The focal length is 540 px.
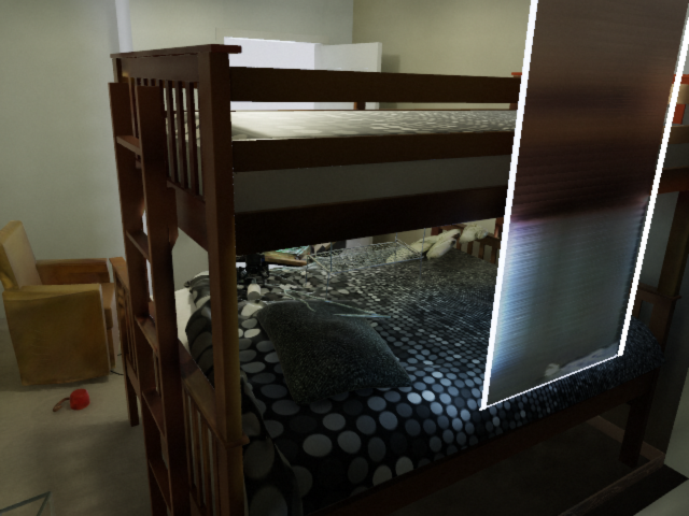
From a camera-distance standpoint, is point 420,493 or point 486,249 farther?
point 486,249

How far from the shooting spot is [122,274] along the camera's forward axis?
96.37 inches

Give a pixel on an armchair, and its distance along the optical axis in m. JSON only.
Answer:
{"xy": [47, 349], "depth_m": 3.123}

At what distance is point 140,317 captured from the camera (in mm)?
1818

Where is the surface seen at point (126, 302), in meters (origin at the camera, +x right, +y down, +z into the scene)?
(-1.033, 0.212, 2.574)

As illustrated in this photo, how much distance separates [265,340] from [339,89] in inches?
48.30

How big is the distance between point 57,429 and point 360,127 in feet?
7.765

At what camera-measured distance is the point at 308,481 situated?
1.517m

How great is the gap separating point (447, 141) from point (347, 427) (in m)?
0.908

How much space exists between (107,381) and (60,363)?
0.927 ft

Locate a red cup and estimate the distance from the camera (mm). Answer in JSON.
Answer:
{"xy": [78, 401], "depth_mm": 2994}

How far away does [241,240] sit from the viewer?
122.4cm

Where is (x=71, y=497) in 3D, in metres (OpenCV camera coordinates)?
(-1.204, 1.057, 2.397)

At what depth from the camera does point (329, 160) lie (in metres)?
1.286

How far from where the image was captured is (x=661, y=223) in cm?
254.7

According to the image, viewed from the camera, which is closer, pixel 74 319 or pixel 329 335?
pixel 329 335

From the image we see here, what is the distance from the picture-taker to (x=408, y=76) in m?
1.337

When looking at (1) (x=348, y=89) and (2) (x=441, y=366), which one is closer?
(1) (x=348, y=89)

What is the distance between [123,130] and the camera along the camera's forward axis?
1.666 m

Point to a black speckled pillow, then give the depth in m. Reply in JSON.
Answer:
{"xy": [313, 355], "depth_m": 1.825}
